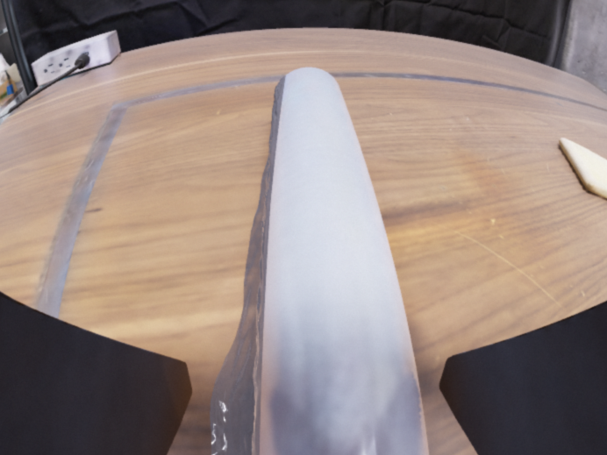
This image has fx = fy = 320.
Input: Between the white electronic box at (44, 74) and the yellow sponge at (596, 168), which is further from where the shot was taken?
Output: My answer is the white electronic box.
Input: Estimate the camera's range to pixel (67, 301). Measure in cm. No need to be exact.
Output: About 12 centimetres from the camera.
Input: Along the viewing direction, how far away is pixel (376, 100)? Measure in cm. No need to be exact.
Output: I'd estimate 27 centimetres.
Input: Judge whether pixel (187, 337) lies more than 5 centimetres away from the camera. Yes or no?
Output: Yes
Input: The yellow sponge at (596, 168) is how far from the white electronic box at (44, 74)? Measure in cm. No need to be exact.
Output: approx 73 centimetres
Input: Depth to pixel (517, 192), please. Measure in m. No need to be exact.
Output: About 0.19 metres from the camera.
